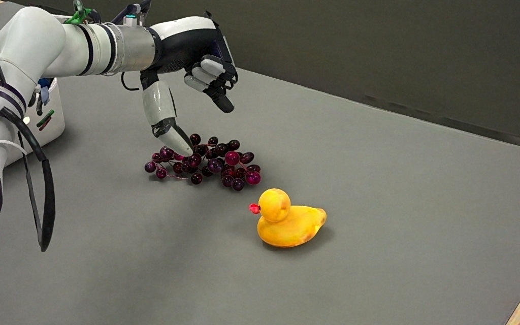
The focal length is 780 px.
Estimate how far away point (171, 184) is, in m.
1.079
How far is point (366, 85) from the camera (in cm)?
139.1
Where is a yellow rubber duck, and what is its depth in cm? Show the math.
Pixel: (295, 222)
Edge pixels: (249, 205), (314, 235)
Apparent size = sqrt((314 - 249)^2 + (235 - 205)^2) = 72 px
Real size ≈ 8.7 cm
Distance = focal length * real size / apparent size = 780 * 8.7 / 72 = 94.2 cm
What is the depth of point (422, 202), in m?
0.988
